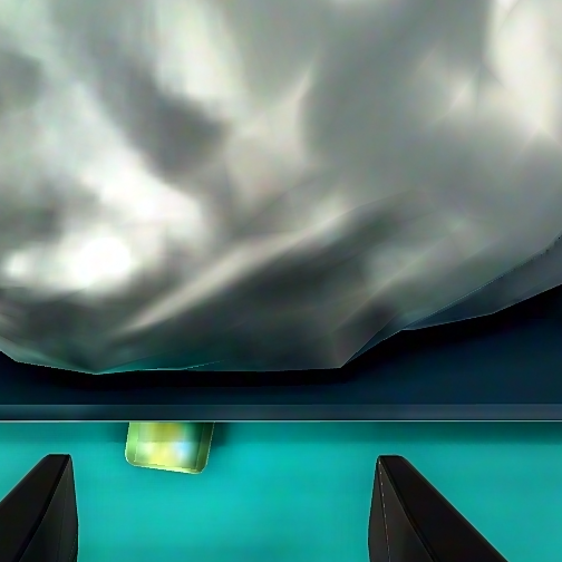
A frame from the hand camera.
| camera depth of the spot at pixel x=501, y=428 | 0.136 m |
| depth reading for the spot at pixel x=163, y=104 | 0.074 m |
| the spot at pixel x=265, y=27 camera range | 0.070 m |
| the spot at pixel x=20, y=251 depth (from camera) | 0.083 m |
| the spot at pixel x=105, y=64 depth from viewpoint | 0.072 m |
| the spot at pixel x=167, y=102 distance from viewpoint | 0.074 m |
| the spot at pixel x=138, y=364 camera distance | 0.095 m |
